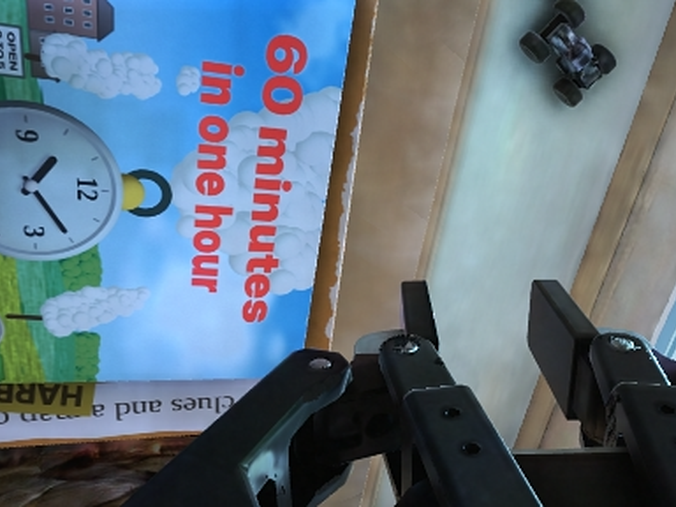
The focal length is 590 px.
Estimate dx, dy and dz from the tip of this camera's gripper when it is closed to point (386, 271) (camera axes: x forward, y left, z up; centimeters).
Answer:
(19.4, 1.0, 0.5)

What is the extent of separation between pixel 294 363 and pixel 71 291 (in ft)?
0.584

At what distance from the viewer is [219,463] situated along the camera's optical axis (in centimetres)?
9.0

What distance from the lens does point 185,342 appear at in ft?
0.928

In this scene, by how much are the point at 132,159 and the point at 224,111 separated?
41 mm

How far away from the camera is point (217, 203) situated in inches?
10.03

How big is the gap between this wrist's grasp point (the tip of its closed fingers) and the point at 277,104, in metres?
0.124

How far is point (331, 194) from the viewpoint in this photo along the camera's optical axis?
0.274m

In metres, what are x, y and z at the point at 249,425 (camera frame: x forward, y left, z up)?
(0.099, 0.015, -0.029)

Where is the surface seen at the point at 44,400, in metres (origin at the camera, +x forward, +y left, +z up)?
(0.299, 0.143, -0.072)

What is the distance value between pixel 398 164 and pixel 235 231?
0.370ft

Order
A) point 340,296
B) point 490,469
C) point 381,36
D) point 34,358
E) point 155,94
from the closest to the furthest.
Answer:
1. point 490,469
2. point 155,94
3. point 34,358
4. point 381,36
5. point 340,296

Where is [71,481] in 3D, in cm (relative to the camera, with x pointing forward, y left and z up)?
(31.3, 13.7, -11.7)

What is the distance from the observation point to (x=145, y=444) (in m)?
0.349

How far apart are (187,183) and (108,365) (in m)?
0.097

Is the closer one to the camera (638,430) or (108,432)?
(638,430)

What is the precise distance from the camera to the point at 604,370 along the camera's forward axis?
0.110 m

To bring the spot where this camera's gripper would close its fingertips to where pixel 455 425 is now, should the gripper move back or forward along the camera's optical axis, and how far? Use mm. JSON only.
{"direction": "back", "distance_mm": 78}

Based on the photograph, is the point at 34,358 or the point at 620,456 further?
the point at 34,358

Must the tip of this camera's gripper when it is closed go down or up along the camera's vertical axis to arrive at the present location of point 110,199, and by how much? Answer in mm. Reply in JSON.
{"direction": "up", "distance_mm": 38}

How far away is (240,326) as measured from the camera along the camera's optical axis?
0.285m

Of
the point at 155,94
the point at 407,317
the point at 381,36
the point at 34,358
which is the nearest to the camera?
the point at 407,317

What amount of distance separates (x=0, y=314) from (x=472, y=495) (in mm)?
243

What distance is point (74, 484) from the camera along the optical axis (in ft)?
1.019

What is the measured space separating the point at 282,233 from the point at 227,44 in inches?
3.25

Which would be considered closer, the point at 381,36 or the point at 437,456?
the point at 437,456

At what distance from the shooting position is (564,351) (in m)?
0.135
